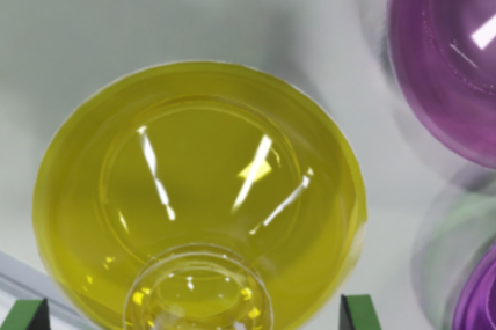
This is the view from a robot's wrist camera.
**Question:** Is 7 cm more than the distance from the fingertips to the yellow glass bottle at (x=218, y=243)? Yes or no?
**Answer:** Yes.

